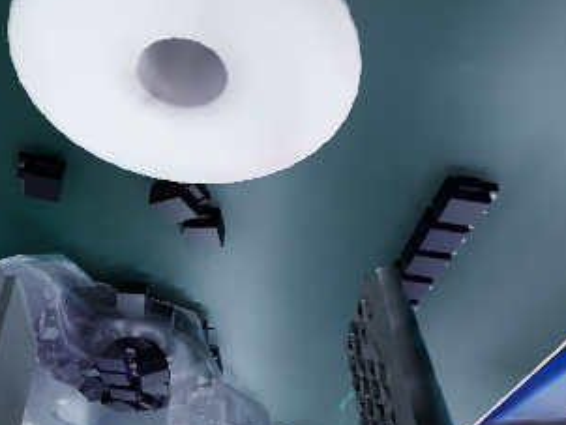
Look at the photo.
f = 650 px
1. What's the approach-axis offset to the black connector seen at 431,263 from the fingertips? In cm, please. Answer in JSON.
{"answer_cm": 9.0}
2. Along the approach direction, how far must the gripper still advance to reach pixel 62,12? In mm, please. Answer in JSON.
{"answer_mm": 32}
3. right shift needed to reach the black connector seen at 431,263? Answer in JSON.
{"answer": true}
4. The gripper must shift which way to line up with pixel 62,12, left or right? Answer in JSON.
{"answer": "left"}
